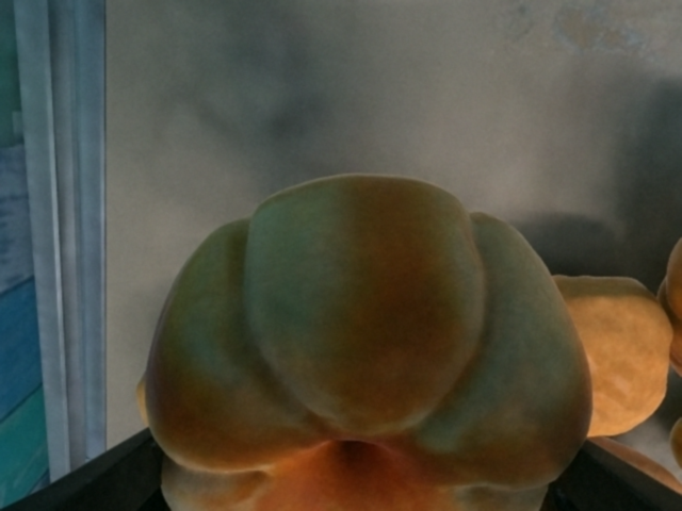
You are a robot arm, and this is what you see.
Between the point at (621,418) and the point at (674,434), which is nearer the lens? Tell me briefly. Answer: The point at (621,418), it seems.
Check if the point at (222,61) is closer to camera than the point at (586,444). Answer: No
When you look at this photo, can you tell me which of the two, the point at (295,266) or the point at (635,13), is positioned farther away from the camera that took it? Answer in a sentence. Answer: The point at (635,13), it's more distant.
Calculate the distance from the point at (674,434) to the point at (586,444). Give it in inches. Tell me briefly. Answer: Close to 6.7 inches.
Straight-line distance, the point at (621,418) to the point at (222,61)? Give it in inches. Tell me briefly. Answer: Close to 8.1 inches.
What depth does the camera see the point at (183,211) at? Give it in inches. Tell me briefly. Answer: Roughly 6.2 inches from the viewpoint.
